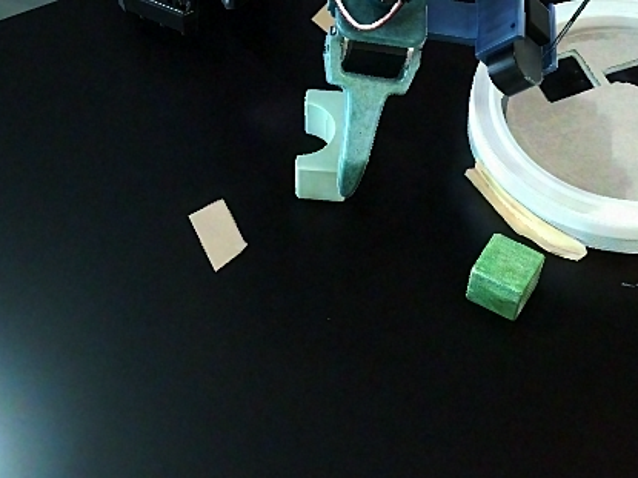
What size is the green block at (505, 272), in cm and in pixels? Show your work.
Physical size ≈ 3.9 cm
Edge pixels: (488, 308), (521, 242)
Size in pixels = sqrt((521 - 488)^2 + (308 - 242)^2) = 74 px
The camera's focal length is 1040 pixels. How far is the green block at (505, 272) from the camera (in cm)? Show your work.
Distance = focal length * physical size / size in pixels = 1040 * 3.9 / 74 = 54.8 cm
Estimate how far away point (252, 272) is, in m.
0.58
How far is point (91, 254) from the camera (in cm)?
59.1
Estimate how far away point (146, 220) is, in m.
0.60
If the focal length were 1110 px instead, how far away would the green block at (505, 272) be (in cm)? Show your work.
Distance = focal length * physical size / size in pixels = 1110 * 3.9 / 74 = 58.5 cm
